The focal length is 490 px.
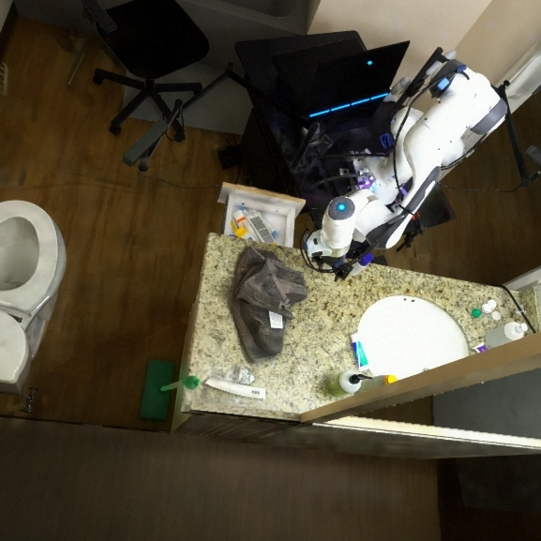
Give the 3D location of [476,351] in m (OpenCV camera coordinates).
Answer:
(0.713, 0.279, 1.697)

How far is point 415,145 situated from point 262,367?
0.76 meters

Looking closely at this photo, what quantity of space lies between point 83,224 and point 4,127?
0.64 metres

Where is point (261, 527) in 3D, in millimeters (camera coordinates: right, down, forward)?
(-39, 1087, 2077)

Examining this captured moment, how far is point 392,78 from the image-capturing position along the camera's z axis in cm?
196.8

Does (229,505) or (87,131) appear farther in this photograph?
(87,131)

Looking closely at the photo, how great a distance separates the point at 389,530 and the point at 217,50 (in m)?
2.63

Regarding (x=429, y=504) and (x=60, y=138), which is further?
(x=60, y=138)

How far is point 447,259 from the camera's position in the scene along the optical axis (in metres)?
2.86

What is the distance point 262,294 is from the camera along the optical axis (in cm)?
145.6

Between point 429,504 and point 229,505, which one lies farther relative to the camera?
point 429,504

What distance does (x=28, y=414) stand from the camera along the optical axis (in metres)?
2.01

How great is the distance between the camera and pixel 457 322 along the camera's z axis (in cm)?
172.9

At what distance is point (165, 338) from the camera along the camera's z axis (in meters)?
2.27

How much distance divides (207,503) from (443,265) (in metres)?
1.78

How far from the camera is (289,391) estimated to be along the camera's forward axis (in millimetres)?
1473

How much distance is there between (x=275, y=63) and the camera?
1914 millimetres
